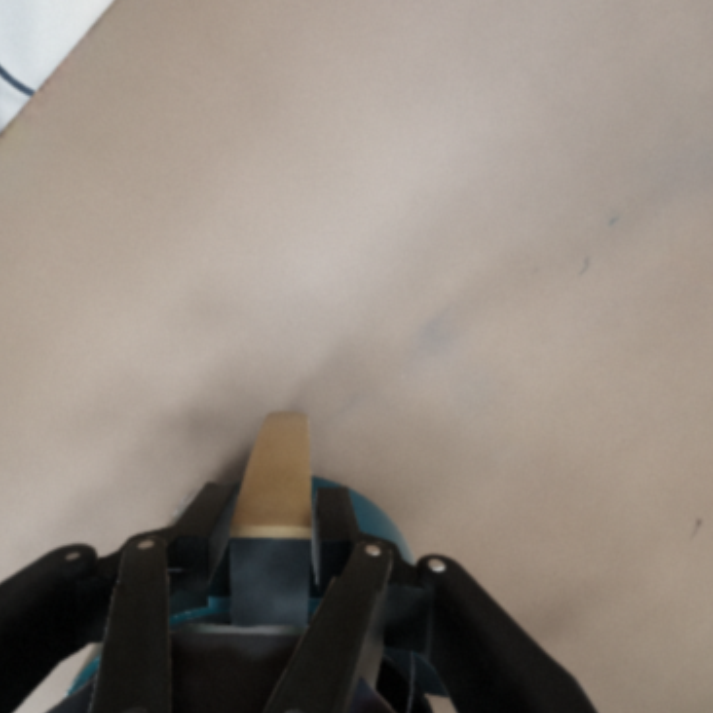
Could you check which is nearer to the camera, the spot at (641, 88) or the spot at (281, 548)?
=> spot at (281, 548)
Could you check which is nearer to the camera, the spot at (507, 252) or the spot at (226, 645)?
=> spot at (226, 645)
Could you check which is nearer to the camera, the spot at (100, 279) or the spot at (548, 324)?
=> spot at (100, 279)
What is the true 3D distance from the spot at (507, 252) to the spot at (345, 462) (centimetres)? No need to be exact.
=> 20
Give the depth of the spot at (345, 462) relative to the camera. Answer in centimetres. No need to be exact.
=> 28
